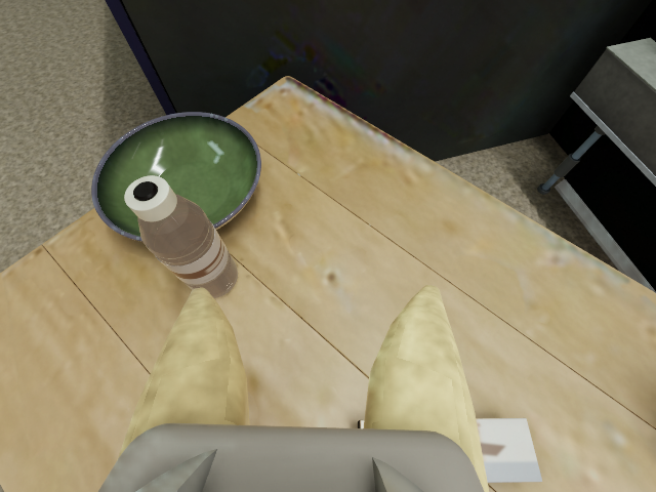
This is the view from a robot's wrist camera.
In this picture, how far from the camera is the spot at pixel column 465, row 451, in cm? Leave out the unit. 7.1
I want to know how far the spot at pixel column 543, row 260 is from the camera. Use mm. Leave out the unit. 412
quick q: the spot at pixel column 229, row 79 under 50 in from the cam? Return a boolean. true
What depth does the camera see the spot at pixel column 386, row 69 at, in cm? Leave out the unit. 71.8
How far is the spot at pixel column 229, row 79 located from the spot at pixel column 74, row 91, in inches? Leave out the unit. 39.6
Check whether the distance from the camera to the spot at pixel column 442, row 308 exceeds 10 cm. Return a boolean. true
